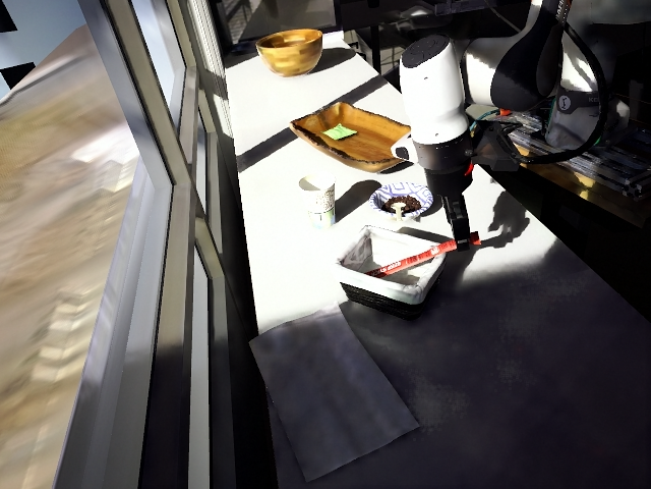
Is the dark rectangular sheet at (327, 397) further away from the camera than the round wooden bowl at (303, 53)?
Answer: No
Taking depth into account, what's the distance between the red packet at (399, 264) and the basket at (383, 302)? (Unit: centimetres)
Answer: 8.0 cm
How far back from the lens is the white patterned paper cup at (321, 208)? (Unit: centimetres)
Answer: 107.4 cm
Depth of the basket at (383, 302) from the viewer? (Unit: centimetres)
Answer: 85.1 cm
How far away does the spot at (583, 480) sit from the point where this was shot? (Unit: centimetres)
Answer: 59.7 cm
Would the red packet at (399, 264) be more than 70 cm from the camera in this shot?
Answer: Yes
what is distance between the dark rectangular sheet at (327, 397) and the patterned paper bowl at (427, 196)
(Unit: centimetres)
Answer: 57.0 cm
